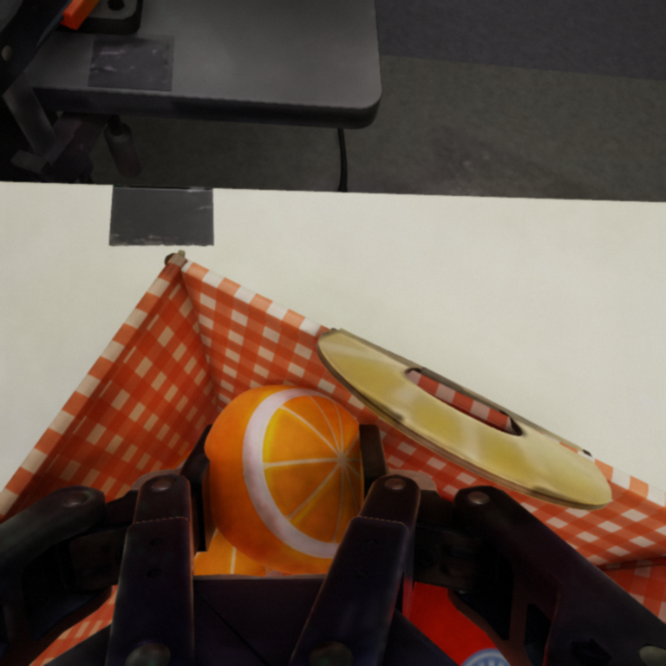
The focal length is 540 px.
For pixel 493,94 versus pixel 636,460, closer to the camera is pixel 636,460.
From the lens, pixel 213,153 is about 4 feet away.
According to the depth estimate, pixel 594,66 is 5 feet from the camera.
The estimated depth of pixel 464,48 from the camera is 5 feet.
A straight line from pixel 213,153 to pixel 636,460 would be 4 feet long.
